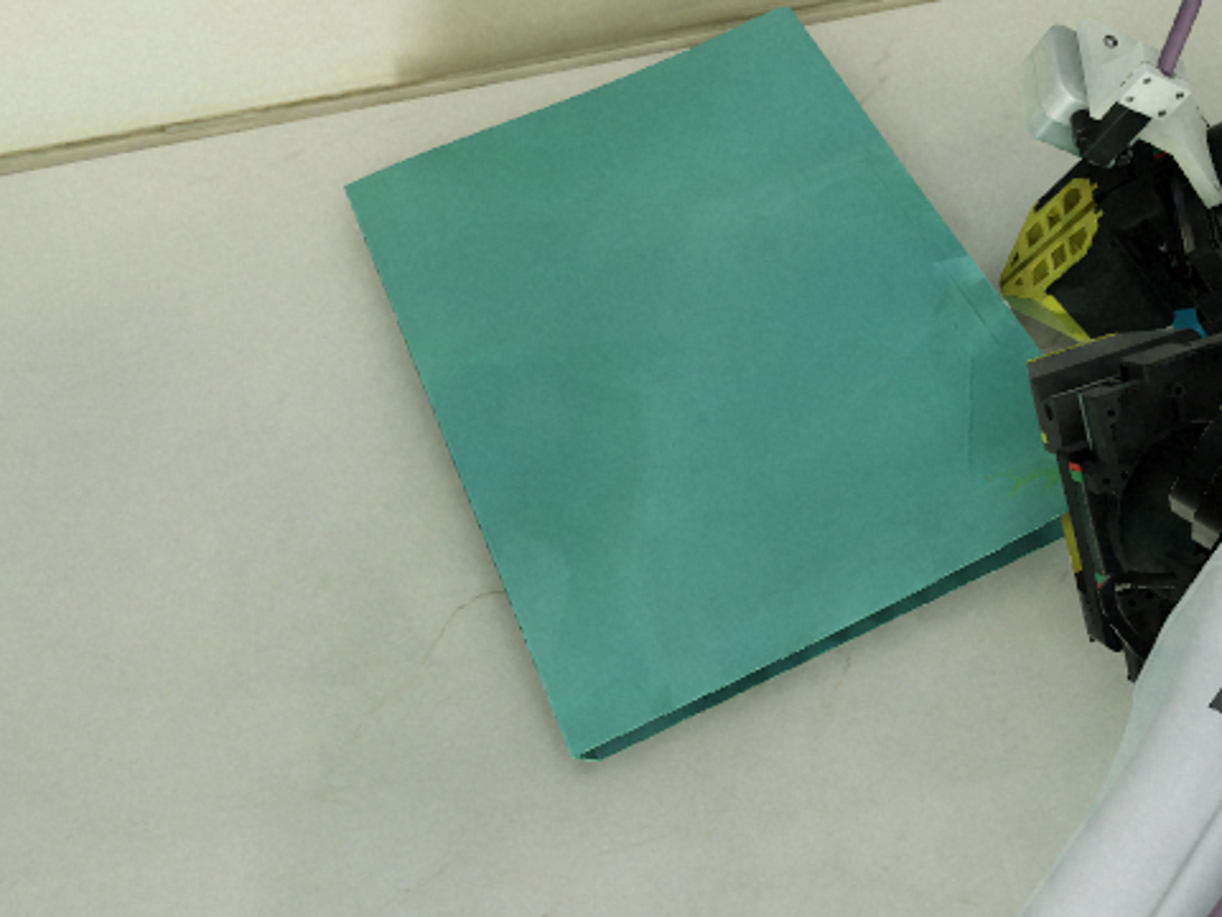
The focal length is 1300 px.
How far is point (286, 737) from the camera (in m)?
0.506
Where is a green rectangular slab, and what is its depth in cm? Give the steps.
Location: (678, 329)
Endpoints: (458, 478), (977, 267)
Span in pixels = sqrt((977 - 458)**2 + (478 - 267)**2) = 560 px
Physical span ~ 23.7 cm
Distance from the camera = focal length * physical span / span in pixels = 1300 * 23.7 / 560 = 55.0 cm
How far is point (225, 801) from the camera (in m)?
0.494
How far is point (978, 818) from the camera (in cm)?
47.7
